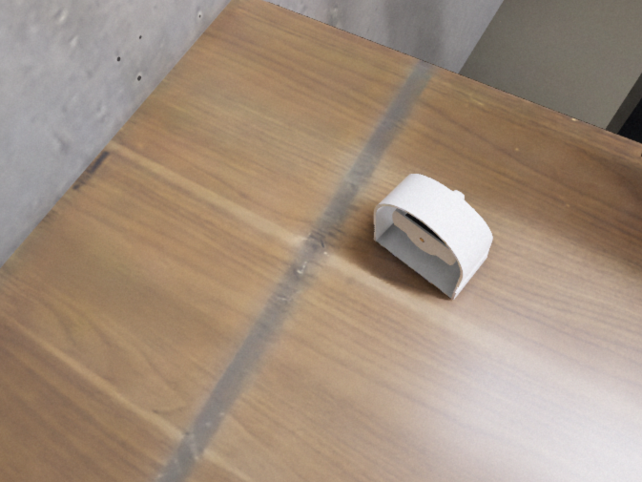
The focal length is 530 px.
how far is it the spot at (x=28, y=242) to the spot at (x=589, y=161)
a. 484 millimeters
b. 1034 millimeters
a
Would the spot at (x=589, y=81) be farther from the viewpoint than the spot at (x=438, y=102)?
a. Yes
b. No
a
Of the spot at (x=133, y=473) and the spot at (x=28, y=242), which one is farther from the camera?
a. the spot at (x=133, y=473)
b. the spot at (x=28, y=242)
b
Camera-to-spot at (x=501, y=366) range?
a. 386 millimeters
b. 1495 millimeters
c. 759 millimeters
d. 2945 millimeters
a
How far from the camera would you say the spot at (x=632, y=222) is?
a. 806 millimeters
b. 222 millimeters
c. 423 millimeters
c
How far into the scene is the spot at (x=589, y=161), counting from the camera?
a. 3544 millimeters
b. 895 millimeters
c. 450 millimeters
d. 1781 millimeters
c
